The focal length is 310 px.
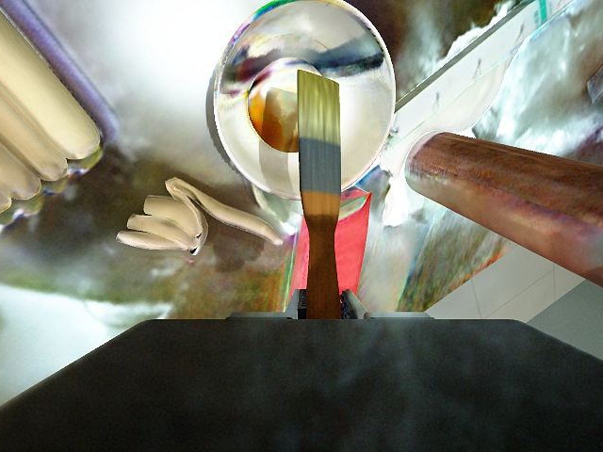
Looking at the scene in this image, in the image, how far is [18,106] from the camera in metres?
0.23

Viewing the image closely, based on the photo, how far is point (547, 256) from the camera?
9.49 inches

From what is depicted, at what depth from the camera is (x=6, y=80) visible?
227 mm

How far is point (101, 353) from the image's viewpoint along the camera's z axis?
0.08 meters

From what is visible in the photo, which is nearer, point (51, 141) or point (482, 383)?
point (482, 383)

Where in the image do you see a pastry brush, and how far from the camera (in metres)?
(322,260), 0.181 metres

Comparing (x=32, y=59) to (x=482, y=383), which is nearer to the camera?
(x=482, y=383)

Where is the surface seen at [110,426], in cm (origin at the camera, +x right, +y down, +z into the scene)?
(-3.2, 3.3, 5.3)

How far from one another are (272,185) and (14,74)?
19.7cm

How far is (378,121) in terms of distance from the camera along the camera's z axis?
284mm

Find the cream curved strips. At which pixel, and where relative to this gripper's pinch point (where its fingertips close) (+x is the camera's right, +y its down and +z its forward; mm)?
(172,222), offset (-138, -53, 122)

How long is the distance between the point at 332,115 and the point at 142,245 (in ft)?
0.75

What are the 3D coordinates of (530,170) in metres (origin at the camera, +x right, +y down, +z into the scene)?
(0.186, -0.045, 0.248)

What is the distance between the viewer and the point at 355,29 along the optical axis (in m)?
0.25

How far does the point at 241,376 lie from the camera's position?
6.9cm

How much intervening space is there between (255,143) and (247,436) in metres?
0.28

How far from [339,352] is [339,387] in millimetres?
17

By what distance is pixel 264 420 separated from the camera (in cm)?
5.4

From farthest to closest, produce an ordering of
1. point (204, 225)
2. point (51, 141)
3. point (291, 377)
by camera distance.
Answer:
point (204, 225) → point (51, 141) → point (291, 377)
